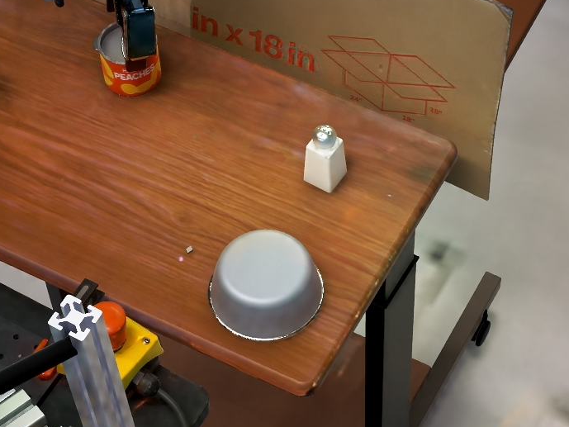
<question>For the log: distance between the metallic grey bowl @ (264, 301) and the white salt shaker @ (316, 171)? A rough figure will do. Tell me briefly.</question>
<answer>roughly 0.2 m</answer>
<question>For this image, determine the depth of the white salt shaker @ (316, 171). A rough figure will do. Tell me briefly.</question>
<answer>Depth: 1.8 m.</answer>
<question>If I drew a straight line from the surface at (331, 111) to the surface at (347, 315), how long would it be? A rough figure will do. Tell me briefly.</question>
<answer>Straight line: 0.3 m.</answer>
